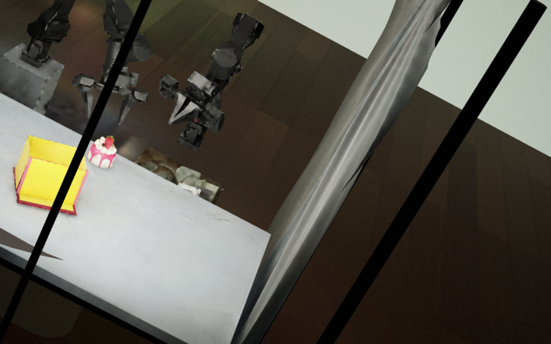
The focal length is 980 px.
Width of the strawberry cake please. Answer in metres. Maybe 0.07 meters.
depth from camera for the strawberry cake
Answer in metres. Maybe 2.46 meters.
